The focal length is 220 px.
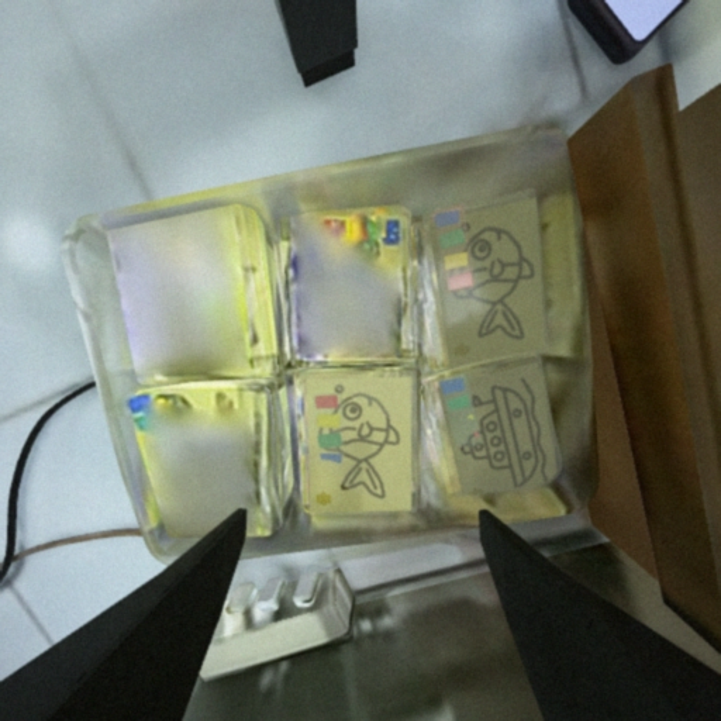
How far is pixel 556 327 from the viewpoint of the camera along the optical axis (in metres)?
0.170

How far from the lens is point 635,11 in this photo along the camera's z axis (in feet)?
0.570

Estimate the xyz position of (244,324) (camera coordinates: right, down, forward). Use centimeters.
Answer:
(-8.6, -2.7, 16.4)

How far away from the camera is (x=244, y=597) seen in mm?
246

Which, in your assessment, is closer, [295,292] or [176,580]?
[176,580]

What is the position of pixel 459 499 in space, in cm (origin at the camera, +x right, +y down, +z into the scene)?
(8.6, 12.0, 19.1)

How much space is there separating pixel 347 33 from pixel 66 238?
0.253 m

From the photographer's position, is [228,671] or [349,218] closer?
[349,218]

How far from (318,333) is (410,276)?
8.8cm

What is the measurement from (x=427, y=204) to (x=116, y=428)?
301 millimetres

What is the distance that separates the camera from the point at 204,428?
173 millimetres

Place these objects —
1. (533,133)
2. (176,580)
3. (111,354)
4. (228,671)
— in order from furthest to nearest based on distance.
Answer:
(228,671) → (111,354) → (533,133) → (176,580)

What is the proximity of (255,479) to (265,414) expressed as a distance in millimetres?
54

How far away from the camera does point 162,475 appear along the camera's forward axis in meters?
0.179

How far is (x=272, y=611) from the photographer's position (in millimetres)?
236

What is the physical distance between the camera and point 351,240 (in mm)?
176

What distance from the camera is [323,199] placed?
0.536 feet
